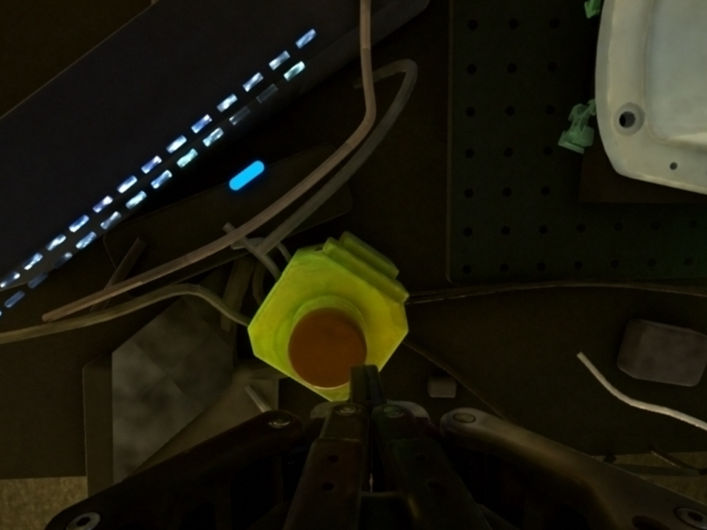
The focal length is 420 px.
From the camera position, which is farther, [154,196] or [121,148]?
[154,196]

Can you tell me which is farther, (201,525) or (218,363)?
(218,363)

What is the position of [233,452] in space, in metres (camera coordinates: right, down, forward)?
(-0.028, 0.043, 0.095)

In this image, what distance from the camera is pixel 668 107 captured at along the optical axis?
214 mm

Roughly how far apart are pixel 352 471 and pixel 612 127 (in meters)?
0.231

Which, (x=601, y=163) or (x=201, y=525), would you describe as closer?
(x=201, y=525)

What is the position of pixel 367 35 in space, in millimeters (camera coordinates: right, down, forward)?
(6, -107, 196)

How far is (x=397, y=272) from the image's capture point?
0.246 meters

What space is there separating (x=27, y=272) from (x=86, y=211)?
0.071 metres

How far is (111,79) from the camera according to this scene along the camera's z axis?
21.2 centimetres

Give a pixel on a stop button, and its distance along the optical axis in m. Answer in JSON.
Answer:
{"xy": [337, 297], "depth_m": 0.230}

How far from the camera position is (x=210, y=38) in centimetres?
21.1

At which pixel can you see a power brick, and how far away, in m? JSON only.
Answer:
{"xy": [665, 359], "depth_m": 0.297}

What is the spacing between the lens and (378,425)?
10.9cm

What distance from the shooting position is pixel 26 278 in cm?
26.5

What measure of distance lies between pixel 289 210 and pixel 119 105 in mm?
102

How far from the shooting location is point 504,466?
0.351 ft

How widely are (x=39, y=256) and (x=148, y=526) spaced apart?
20.5 cm

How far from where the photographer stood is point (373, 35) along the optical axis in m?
0.250
